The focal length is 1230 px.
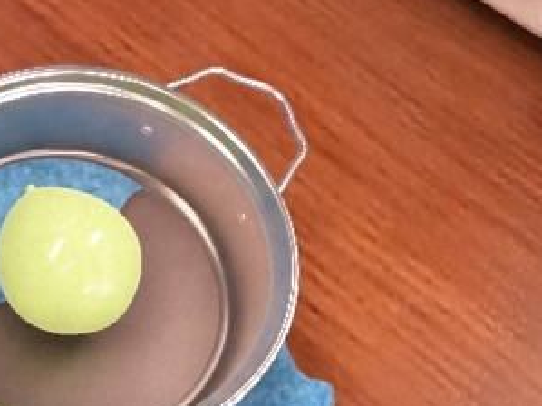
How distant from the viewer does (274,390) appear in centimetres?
31.4

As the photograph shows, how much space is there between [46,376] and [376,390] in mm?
91

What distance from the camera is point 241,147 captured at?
1.035ft

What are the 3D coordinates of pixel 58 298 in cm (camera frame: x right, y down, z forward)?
(-4.9, 2.2, 28.1)

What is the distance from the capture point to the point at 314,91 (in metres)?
0.38

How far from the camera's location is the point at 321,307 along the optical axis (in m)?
0.34

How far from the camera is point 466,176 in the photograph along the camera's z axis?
0.38 m

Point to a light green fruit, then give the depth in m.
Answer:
[89, 269], 0.281 m

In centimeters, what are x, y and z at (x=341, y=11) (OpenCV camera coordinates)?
(2.3, -6.3, 40.4)

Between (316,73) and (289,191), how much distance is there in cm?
4.6

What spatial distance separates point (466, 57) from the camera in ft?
1.34

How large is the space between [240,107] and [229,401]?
0.389 ft

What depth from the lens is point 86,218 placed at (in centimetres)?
28.5

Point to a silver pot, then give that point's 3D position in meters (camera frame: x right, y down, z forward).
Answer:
(232,318), at (-0.010, 0.030, 0.323)

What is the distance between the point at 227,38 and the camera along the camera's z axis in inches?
15.14
